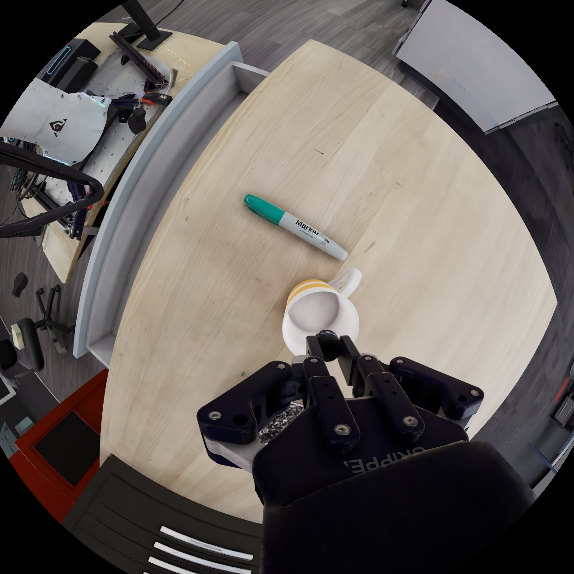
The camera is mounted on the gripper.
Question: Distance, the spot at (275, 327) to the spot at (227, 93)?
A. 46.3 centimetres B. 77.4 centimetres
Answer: A. 46.3 centimetres

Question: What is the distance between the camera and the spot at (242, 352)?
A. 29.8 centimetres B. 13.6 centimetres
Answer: A. 29.8 centimetres

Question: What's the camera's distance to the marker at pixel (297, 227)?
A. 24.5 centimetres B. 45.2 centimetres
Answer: A. 24.5 centimetres

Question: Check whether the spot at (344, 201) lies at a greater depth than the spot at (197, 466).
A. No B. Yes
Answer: A. No

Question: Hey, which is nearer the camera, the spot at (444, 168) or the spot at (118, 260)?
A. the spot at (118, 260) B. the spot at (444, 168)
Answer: B. the spot at (444, 168)

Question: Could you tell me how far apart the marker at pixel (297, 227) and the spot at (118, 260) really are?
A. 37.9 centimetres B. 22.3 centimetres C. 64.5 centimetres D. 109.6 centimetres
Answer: A. 37.9 centimetres

